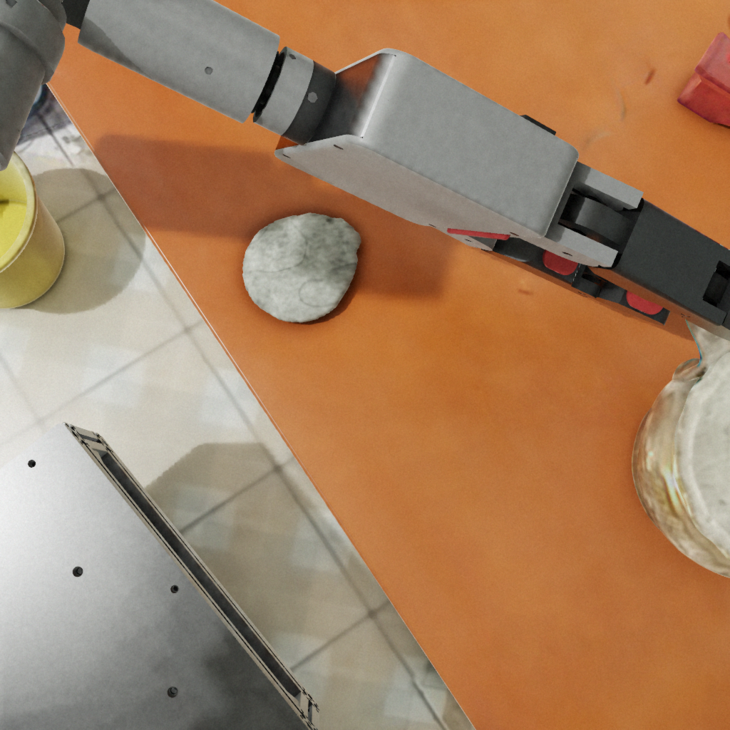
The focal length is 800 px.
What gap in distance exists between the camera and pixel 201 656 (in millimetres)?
976

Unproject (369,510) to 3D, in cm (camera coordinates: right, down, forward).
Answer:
(0.4, 11.2, 61.4)

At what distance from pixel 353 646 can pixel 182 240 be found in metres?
0.95

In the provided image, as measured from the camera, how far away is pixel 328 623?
4.531ft

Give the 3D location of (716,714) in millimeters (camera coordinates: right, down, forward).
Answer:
(266, 265, 603)

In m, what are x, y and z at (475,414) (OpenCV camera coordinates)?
(0.088, 0.039, 0.632)

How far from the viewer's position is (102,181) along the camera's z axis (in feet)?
4.89

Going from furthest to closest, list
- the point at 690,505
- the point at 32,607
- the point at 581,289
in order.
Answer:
the point at 32,607
the point at 581,289
the point at 690,505

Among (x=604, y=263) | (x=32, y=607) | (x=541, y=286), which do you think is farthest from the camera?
(x=32, y=607)

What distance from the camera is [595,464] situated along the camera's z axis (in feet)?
2.07

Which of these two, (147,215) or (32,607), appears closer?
(147,215)

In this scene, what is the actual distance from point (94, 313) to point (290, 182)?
90.3cm

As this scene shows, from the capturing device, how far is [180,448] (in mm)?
1417

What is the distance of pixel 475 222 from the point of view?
17.19 inches

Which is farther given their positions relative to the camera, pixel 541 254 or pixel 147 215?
pixel 147 215

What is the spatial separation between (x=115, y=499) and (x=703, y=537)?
2.335 feet

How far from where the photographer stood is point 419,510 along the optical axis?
616mm

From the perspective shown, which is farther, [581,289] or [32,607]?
[32,607]

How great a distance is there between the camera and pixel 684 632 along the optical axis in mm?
612

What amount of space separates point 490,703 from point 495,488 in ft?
0.52

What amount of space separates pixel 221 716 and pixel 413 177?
805 millimetres

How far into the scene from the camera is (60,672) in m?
0.96

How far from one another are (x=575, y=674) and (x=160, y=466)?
3.158 ft
